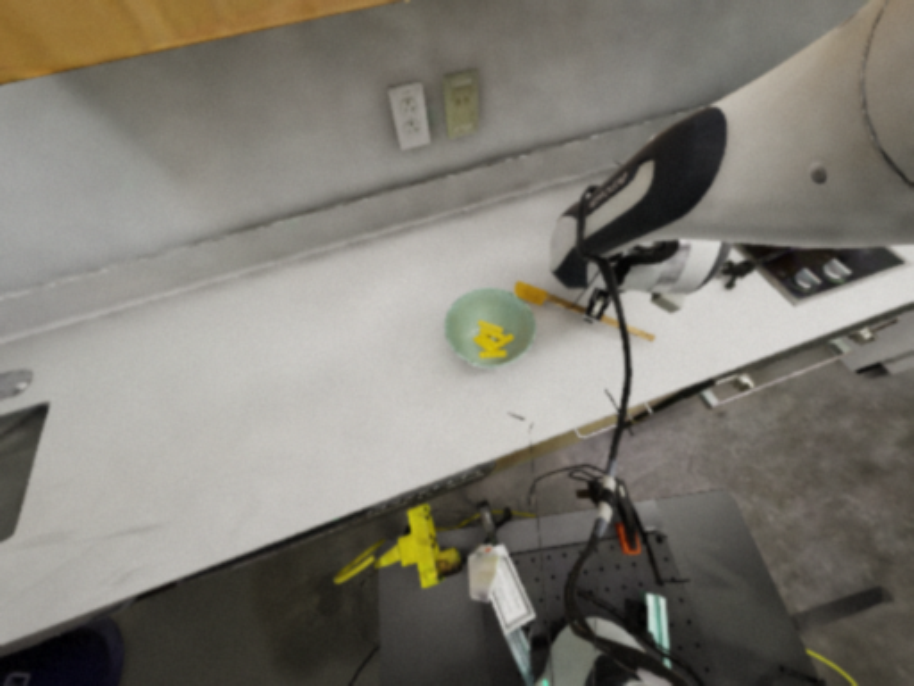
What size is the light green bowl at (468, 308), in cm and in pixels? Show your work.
Real size ≈ 16.8 cm
Opposite edges: (444, 327), (535, 327)
Apparent size = 535 − 444 = 91 px
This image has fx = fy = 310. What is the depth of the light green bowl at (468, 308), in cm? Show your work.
Depth = focal length × real size / apparent size = 310 × 16.8 / 91 = 57.2 cm
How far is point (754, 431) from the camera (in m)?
1.38
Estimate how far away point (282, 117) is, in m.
0.56
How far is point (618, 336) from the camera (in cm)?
64.8
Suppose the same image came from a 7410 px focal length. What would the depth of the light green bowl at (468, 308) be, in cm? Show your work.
Depth = focal length × real size / apparent size = 7410 × 16.8 / 91 = 1368.0 cm
